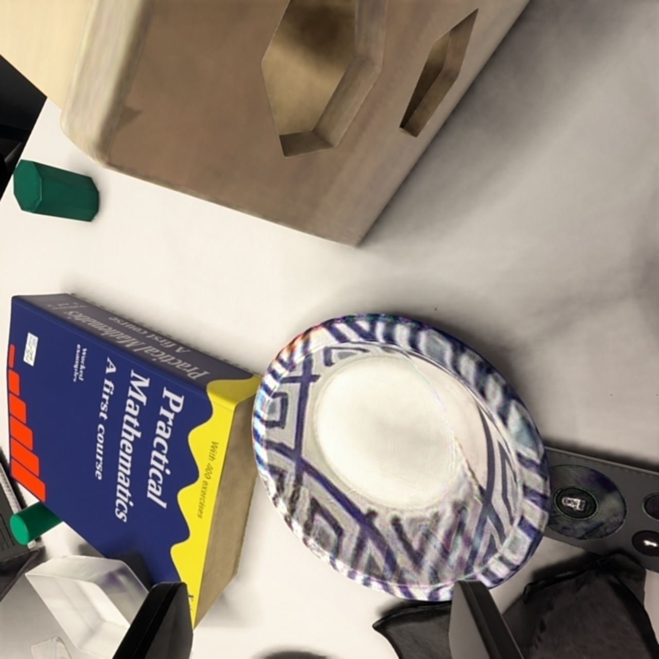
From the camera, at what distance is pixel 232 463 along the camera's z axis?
193 mm

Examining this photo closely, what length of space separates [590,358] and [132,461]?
0.283 metres

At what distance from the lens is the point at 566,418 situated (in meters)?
0.149

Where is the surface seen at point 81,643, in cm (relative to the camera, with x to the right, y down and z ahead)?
(-27.4, 34.7, 33.3)

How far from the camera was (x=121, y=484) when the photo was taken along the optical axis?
22.2 cm

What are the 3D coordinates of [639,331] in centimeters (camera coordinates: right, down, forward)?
(13.7, 0.1, 13.3)

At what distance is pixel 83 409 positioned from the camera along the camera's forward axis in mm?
228

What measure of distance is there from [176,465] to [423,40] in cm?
24.1

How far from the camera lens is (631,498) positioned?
135 mm

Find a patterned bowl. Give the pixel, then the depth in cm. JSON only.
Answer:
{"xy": [350, 446], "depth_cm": 19.4}

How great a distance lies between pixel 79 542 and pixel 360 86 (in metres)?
0.516

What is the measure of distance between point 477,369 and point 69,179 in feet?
1.045

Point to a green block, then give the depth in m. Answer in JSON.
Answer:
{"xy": [79, 204], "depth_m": 0.243}

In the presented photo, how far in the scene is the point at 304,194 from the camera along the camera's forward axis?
0.313 feet

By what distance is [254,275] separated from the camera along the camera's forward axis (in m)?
0.207

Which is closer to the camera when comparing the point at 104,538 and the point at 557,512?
the point at 557,512

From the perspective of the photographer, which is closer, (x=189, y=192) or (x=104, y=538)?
(x=189, y=192)

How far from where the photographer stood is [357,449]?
19.2 cm

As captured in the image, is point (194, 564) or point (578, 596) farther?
point (194, 564)
